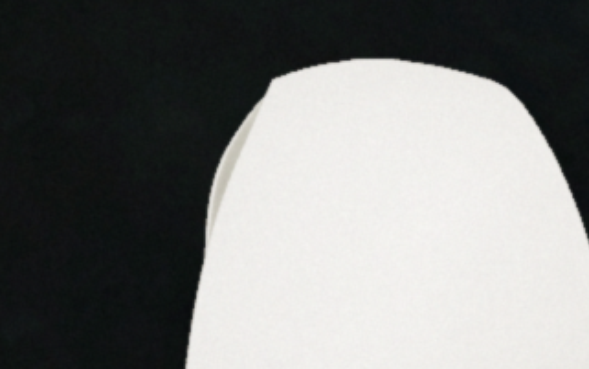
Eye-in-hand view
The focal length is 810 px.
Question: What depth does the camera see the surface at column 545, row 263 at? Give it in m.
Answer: 0.108

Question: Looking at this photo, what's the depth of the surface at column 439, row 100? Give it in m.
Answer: 0.119

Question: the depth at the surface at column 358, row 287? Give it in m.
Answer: 0.103

